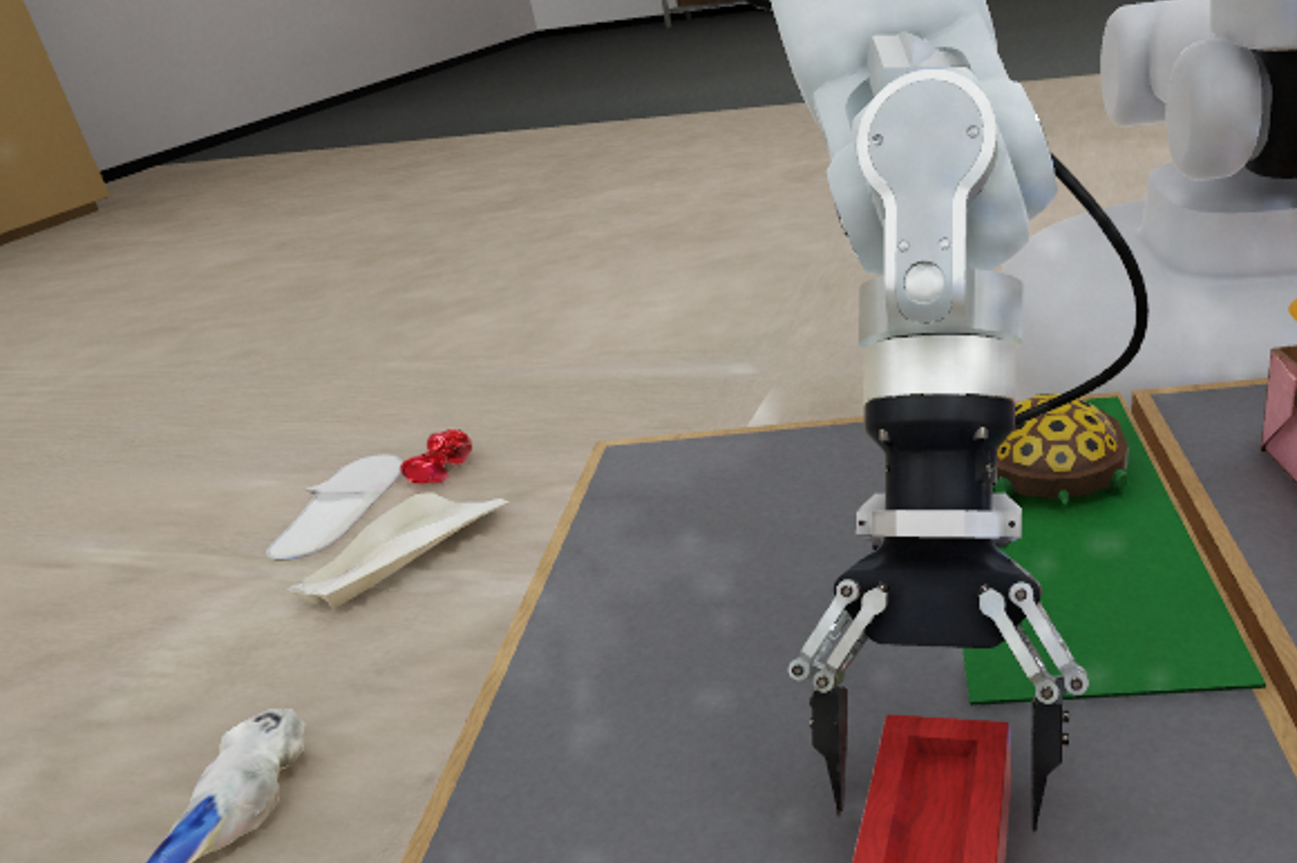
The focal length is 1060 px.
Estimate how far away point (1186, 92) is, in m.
0.963
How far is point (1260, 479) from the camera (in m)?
0.765
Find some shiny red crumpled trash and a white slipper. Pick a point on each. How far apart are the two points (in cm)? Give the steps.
Shiny red crumpled trash: at (414, 466), depth ≈ 148.8 cm
White slipper: at (341, 497), depth ≈ 150.1 cm
Difference in the image plane ≈ 11.7 cm
Depth difference = 150.1 - 148.8 = 1.3 cm
Total distance = sqrt(difference in the image plane^2 + depth difference^2) = sqrt(11.7^2 + 1.3^2) = 11.8 cm
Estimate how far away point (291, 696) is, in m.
1.111
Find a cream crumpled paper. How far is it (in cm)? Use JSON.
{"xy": [412, 528], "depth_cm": 136.9}
